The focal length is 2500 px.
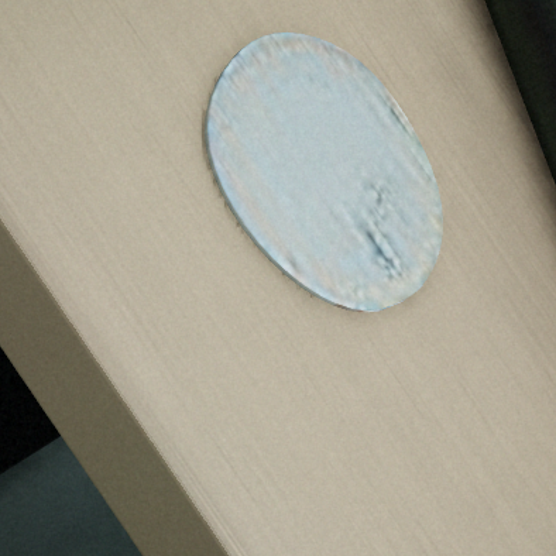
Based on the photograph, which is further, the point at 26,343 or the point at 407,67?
the point at 407,67

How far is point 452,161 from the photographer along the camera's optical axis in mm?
661

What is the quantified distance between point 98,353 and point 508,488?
124mm

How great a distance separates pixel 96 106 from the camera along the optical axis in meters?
0.585

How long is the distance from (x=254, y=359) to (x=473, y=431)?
6.9cm

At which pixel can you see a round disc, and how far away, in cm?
(291, 119), 62.4 cm

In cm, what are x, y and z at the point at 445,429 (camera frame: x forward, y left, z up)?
(61.6, -4.1, -3.7)

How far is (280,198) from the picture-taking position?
23.98 inches

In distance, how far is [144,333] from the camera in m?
0.565

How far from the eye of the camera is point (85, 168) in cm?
57.5

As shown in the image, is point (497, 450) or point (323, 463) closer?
point (323, 463)

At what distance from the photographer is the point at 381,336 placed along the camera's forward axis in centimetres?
61.5

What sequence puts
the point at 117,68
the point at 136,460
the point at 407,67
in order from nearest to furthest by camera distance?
the point at 136,460 < the point at 117,68 < the point at 407,67

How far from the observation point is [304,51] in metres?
0.638

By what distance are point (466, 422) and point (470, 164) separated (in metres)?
0.080

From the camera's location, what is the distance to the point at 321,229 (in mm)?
614

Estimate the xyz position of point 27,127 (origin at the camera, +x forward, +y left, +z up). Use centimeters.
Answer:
(56.8, 5.7, 3.4)
